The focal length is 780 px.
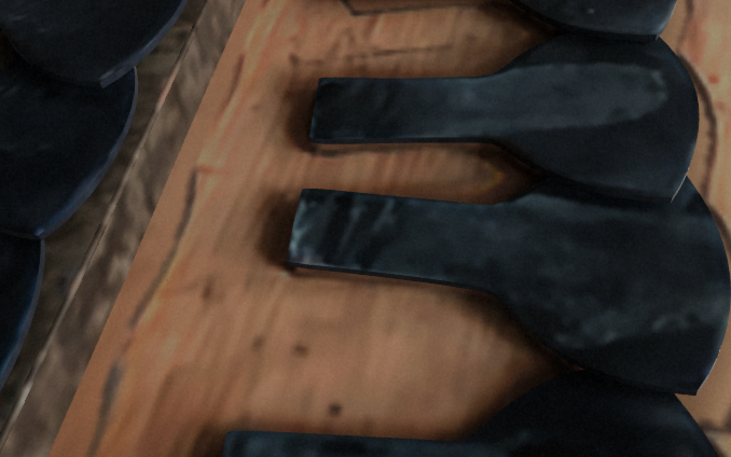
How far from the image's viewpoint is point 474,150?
16.9 cm

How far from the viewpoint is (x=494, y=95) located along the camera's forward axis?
17.3 cm

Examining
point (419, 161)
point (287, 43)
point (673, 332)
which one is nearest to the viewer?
point (673, 332)

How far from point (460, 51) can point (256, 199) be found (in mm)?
61

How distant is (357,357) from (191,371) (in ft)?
0.104

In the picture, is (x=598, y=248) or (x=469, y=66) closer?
(x=598, y=248)

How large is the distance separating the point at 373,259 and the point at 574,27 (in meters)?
0.074

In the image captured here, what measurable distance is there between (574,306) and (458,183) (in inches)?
1.48

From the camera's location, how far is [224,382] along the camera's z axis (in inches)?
5.73

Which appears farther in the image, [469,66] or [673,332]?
[469,66]

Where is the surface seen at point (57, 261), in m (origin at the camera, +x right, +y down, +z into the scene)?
(-0.058, 0.006, 0.147)

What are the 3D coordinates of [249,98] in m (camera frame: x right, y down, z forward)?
(-0.028, -0.031, 0.185)

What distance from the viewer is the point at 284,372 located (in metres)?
0.145

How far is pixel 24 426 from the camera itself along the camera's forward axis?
0.437ft

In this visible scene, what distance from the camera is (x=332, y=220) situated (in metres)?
0.158

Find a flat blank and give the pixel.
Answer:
(573,250)

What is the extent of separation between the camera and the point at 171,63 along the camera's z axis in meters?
0.174

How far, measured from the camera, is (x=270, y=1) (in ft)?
0.669
